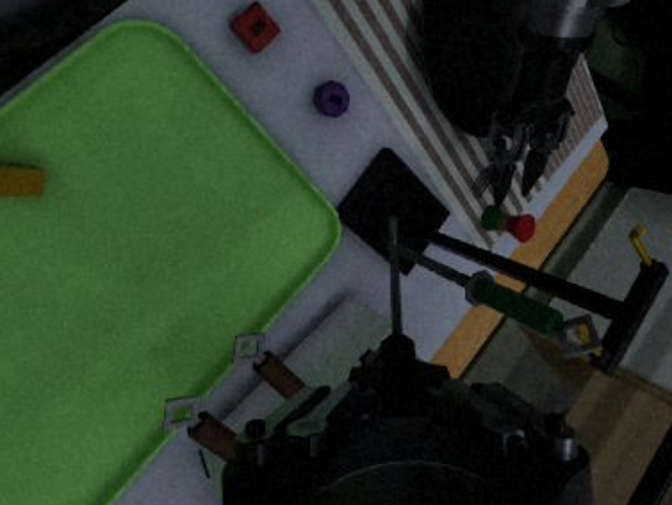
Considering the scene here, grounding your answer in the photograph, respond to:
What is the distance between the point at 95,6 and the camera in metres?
0.64

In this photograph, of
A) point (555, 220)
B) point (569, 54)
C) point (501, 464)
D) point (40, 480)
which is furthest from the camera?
point (555, 220)

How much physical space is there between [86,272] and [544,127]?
441mm

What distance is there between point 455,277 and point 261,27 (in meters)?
0.26

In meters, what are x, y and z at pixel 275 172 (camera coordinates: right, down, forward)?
(-0.052, -0.077, 0.402)

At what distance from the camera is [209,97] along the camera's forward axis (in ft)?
1.17

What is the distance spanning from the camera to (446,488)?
81mm

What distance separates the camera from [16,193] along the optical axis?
0.985 ft

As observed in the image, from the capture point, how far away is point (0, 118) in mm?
299

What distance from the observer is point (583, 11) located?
1.060ft

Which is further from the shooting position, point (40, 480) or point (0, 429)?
point (40, 480)

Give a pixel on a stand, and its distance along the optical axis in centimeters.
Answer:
(359, 211), 43.9 centimeters

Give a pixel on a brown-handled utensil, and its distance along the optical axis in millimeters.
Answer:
(282, 377), 365 millimeters

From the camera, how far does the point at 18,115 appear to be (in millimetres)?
309

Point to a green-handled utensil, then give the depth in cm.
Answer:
[519, 304], 29.2 cm

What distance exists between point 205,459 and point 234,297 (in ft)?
0.48

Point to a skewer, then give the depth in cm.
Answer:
(204, 425), 34.7 cm

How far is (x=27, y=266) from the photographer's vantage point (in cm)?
34.3

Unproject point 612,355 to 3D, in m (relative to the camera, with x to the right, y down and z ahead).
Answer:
(0.179, 0.065, 0.268)

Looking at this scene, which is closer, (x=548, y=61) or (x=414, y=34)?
(x=548, y=61)

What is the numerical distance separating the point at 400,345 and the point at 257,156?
9.27 inches
